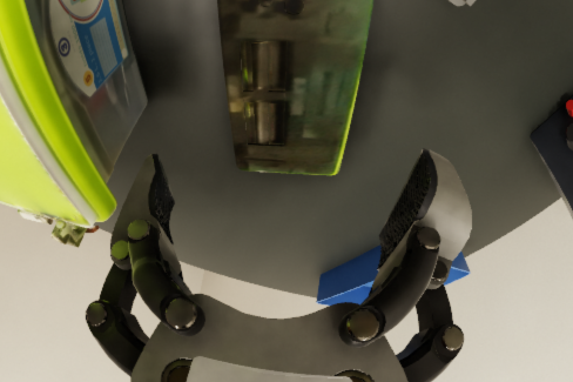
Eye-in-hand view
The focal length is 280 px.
> Under 90 millimeters from my fingertips to the flat rectangular case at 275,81?
a: No b: Yes
b
> Question for the scene: gripper goes 74 millimeters ahead in its facing direction — is the point at 328,155 still beyond it?
a: Yes b: No
b
> Determine whether the point at 328,155 is positioned to the right of the gripper in the frame.
a: Yes b: No
a
> Right or left: which way to slide the gripper toward the point at 396,52?
a: right b: left
a
> distance from fingertips to the point at 235,124?
a: 35 millimeters b: 64 millimeters
b
> Depth of the point at 396,52 from the viewer?
a: 529 millimeters b: 287 millimeters c: 155 millimeters d: 84 millimeters
c
